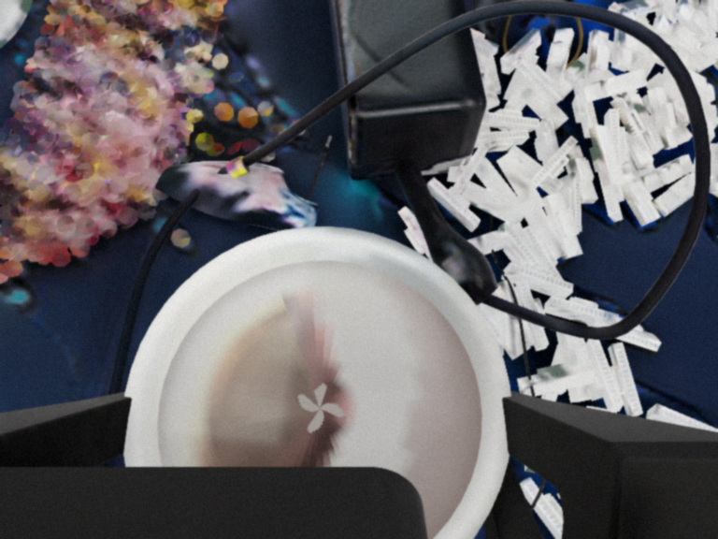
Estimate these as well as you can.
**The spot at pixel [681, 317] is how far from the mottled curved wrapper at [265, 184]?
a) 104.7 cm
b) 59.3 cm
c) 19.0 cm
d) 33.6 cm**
c) 19.0 cm

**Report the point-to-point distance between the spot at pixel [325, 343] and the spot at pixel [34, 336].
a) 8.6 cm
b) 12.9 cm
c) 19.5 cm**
c) 19.5 cm

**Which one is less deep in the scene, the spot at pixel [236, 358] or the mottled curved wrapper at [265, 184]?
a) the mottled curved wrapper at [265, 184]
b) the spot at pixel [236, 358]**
b) the spot at pixel [236, 358]

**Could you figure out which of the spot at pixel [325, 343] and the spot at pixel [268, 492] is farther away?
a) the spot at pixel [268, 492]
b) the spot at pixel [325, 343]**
b) the spot at pixel [325, 343]

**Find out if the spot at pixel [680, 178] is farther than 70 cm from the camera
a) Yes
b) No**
b) No

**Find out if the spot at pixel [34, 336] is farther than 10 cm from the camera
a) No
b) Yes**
b) Yes

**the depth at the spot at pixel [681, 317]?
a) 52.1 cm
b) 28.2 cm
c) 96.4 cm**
b) 28.2 cm

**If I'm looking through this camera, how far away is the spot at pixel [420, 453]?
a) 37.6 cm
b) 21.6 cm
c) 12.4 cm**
c) 12.4 cm

